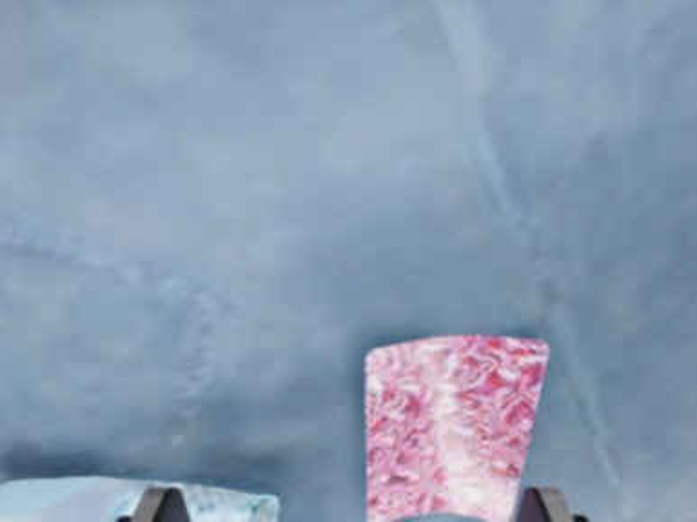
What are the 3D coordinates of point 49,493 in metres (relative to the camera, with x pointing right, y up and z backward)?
(-0.101, -0.081, -0.139)

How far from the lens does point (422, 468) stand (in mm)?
147

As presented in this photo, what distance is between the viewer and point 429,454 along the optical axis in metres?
0.144

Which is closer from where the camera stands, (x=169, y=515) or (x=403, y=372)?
(x=169, y=515)

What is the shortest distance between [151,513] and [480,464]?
0.109 meters

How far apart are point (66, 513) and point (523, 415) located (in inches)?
5.94

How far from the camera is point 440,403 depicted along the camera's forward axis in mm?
134

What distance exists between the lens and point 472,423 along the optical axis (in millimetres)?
137

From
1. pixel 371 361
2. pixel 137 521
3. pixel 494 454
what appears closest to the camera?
pixel 137 521

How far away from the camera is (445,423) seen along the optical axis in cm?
13.8

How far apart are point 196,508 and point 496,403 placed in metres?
0.113

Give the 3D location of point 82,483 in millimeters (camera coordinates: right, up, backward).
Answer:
(-95, -82, -146)

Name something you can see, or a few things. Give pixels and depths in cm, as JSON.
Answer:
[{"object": "pink patterned card", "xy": [438, 390], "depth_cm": 13.1}]

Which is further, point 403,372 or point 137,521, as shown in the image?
point 403,372

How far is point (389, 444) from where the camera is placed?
138 mm

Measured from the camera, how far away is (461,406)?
0.135m

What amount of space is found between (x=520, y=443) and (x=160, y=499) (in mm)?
112

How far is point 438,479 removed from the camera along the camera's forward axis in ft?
0.495
